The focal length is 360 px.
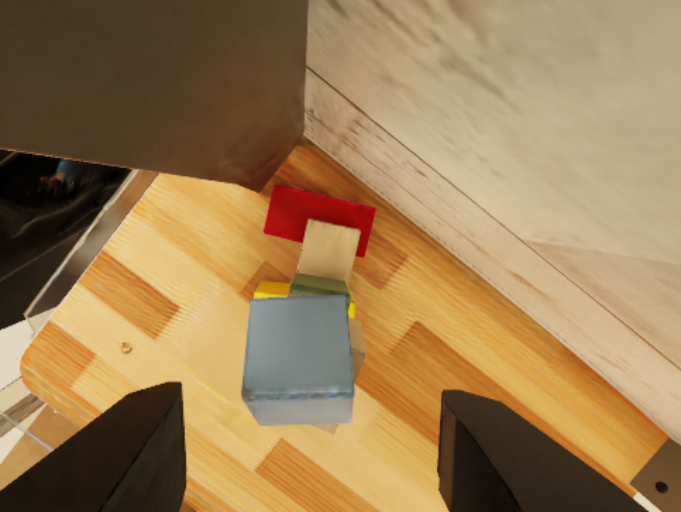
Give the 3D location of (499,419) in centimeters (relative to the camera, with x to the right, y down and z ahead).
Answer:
(2.9, 2.9, 7.2)

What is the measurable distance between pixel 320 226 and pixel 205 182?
3.54 inches

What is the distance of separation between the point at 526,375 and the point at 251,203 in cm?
21.7

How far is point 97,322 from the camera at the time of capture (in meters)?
0.230

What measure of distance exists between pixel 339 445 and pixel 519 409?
0.125 m

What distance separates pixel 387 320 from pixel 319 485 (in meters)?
0.123

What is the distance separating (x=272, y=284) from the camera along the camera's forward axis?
230 millimetres

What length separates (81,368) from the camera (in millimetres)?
234

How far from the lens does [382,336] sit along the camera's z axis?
251 millimetres

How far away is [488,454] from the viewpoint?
0.203ft

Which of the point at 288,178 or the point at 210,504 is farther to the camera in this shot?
the point at 210,504

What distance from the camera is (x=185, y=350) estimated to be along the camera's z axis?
23.9 cm

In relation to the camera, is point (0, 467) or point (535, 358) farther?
point (0, 467)

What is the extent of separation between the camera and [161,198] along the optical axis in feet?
0.730

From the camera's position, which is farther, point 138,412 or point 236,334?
point 236,334

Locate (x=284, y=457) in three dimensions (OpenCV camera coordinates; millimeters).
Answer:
(-40, 136, 257)

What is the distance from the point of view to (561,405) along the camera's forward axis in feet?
0.888
